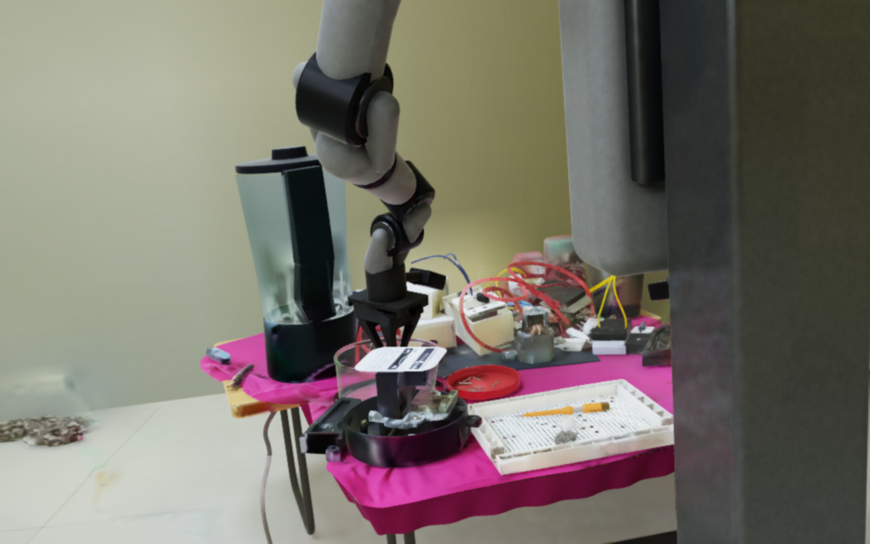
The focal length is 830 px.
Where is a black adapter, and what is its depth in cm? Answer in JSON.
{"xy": [605, 335], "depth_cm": 130.9}
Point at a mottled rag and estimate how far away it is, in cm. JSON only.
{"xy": [70, 430], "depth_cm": 198.1}
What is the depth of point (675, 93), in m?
0.576
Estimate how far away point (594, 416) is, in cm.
105.1
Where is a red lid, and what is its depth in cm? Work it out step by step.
Location: (503, 386)
Opposite edges: (446, 382), (519, 382)
Size in the image = 519 - 446 = 73 px
Physical size: about 10.9 cm
Depth = focal length * physical size / size in the image = 830 * 10.9 / 73 = 123.9 cm
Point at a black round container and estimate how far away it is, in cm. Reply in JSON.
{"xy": [414, 439], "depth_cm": 95.7}
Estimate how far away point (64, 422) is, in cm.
203.9
